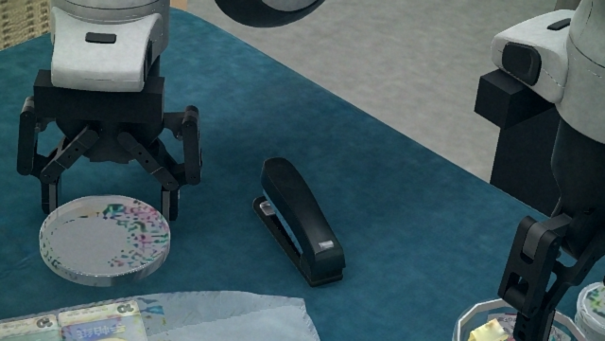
Which sits closer to the camera, point (142, 64) or the black stapler seen at (300, 206), in this frame?
point (142, 64)
Need depth of point (287, 184) from the camera.
about 104 cm
Can you tell me whether point (121, 22) or point (275, 235) is closer to the camera?
point (121, 22)
Depth to point (318, 231), please.
about 101 cm
Find the real distance, not the image one, between the black stapler seen at (300, 206) and point (318, 231).
about 3 cm
